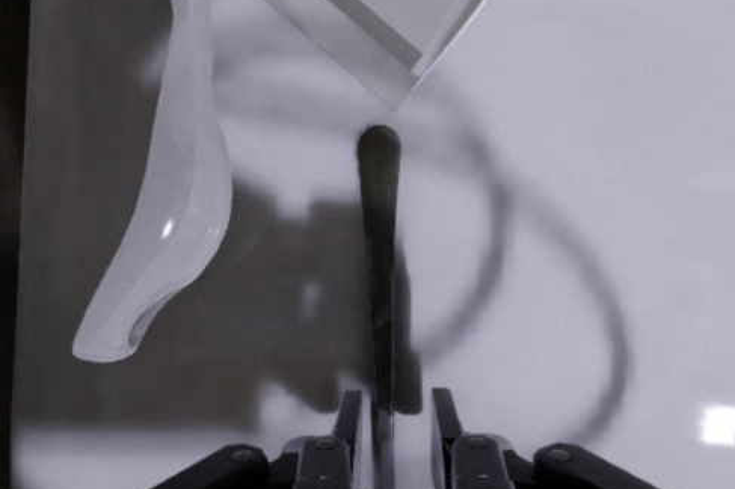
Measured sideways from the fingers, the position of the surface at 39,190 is 5 inches left.
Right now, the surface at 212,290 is 3 inches from the gripper tips.
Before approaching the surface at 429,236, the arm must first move 0 inches right and 2 inches up.
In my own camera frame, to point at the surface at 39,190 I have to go up.
